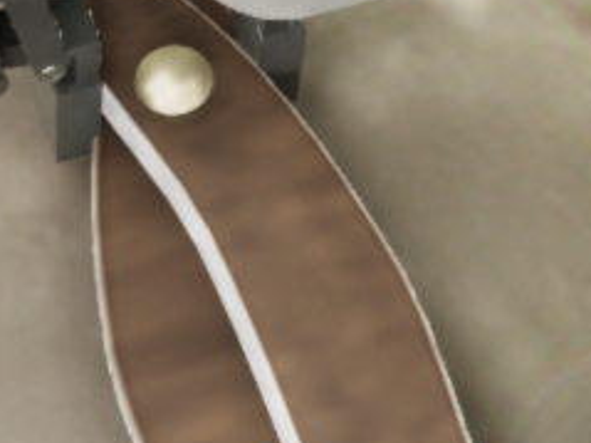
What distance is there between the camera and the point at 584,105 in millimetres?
964

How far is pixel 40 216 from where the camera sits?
94.7 centimetres

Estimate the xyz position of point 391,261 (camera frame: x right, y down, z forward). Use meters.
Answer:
(0.015, 0.006, 0.918)

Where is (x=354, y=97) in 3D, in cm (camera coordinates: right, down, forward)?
(1.0, -2.0, 96.2)

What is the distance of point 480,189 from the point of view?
3.132ft

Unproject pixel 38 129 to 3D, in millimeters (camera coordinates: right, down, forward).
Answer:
(-41, -15, 955)

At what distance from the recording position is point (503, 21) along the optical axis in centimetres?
97.1

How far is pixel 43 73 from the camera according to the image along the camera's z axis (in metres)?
0.914

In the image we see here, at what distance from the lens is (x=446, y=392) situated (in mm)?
908

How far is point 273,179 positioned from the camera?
0.925m

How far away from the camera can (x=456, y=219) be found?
0.951m

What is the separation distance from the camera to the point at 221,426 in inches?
35.83
